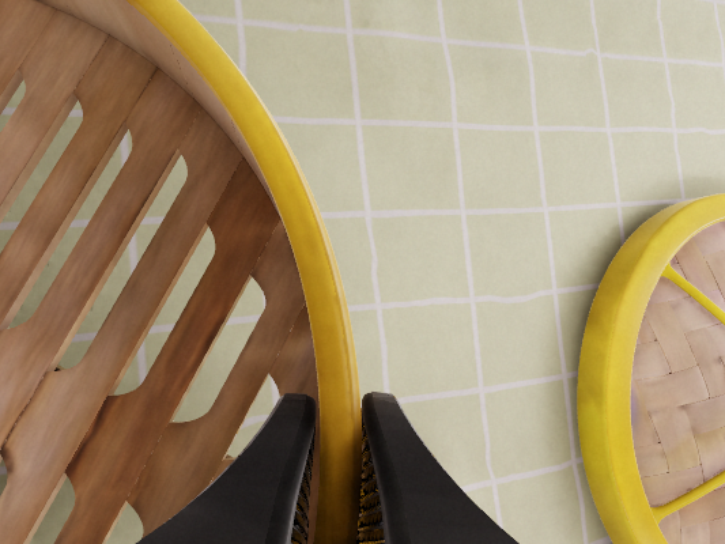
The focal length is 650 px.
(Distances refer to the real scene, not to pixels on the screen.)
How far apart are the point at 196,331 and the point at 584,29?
11.03 inches

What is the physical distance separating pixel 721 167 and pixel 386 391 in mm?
242

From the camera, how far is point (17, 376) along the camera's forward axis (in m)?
0.134

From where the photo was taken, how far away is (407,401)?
26.5 cm

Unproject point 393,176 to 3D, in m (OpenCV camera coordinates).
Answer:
(0.013, -0.041, 0.274)

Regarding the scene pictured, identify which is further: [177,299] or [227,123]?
[177,299]

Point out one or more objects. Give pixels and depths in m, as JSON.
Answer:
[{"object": "bamboo steamer basket", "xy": [78, 412], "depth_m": 0.134}]

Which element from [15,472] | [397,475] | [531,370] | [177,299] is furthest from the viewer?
[531,370]

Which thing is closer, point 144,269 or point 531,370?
point 144,269

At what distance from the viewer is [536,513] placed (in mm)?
287

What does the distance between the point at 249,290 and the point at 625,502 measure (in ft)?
0.618

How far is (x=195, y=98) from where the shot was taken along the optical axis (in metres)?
0.148

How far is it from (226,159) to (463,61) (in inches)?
7.14

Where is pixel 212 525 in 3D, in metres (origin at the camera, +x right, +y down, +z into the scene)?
(-0.017, 0.028, 0.071)

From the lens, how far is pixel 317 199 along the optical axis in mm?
258

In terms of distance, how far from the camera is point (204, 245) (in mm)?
236

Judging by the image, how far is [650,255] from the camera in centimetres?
30.8

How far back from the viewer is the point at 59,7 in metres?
0.148
